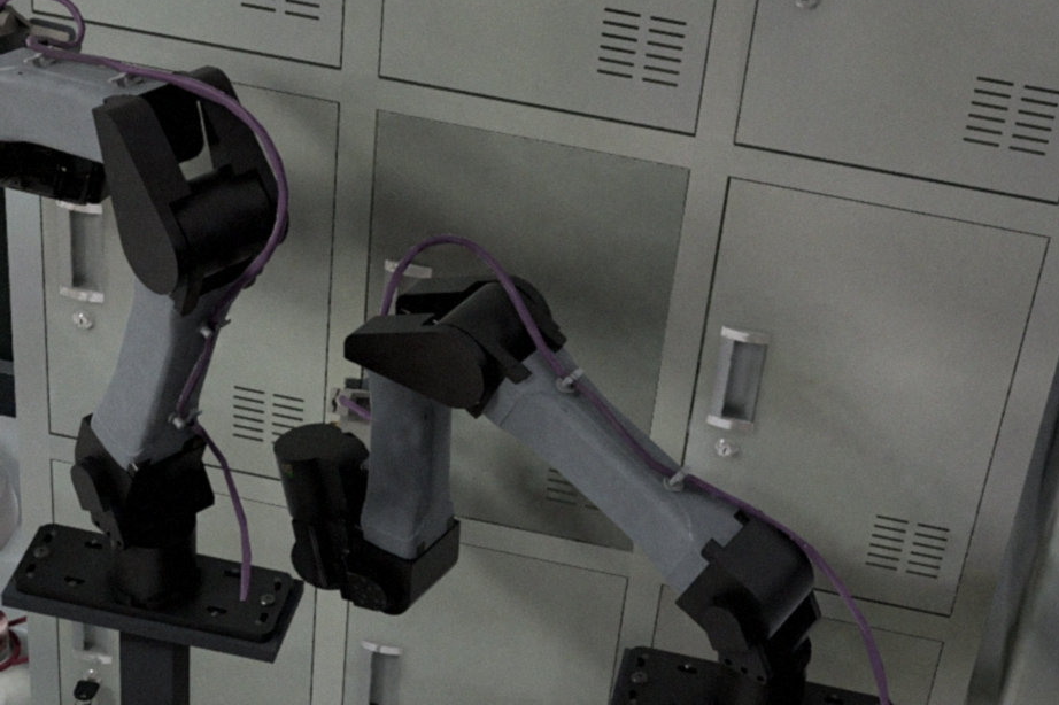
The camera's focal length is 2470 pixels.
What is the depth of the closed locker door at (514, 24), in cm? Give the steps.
Physical size: about 26.4 cm
Edge pixels: (382, 4), (708, 54)
Size in the image = sqrt((708 - 382)^2 + (54 - 4)^2) = 330 px
Depth = focal length * physical size / size in the image = 2470 * 26.4 / 330 = 197.6 cm
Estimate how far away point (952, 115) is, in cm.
193.1
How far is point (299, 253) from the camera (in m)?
2.131
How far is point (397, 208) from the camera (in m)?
2.083
